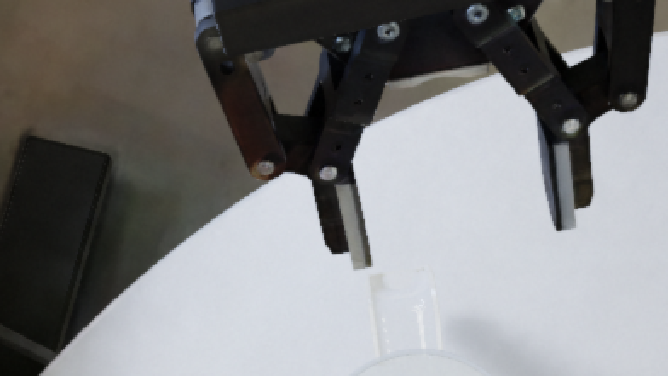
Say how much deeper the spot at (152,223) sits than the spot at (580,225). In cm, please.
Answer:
About 76.1 centimeters further away.
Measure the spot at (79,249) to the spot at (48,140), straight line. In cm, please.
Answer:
Looks like 8.5 centimeters.
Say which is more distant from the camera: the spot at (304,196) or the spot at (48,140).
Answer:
Looks like the spot at (48,140).
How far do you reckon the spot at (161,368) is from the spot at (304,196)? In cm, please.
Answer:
My estimate is 9.5 centimeters.
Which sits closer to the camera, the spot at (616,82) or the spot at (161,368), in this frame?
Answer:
The spot at (616,82), I think.
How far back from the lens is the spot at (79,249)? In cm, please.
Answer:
I'd say 162.1 centimeters.
